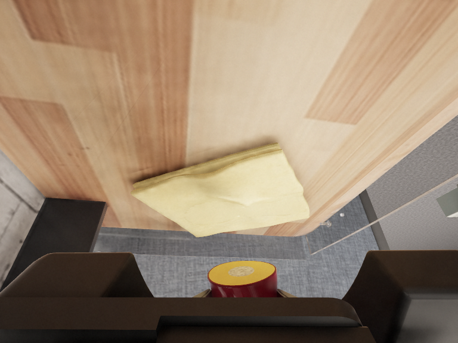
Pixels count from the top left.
tool tip to the yellow cloth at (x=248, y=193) along axis: 44 millimeters.
Up/down to aim the fingers at the yellow cloth (camera frame): Up.
gripper lateral delta to the yellow cloth: Right: 5 millimeters.
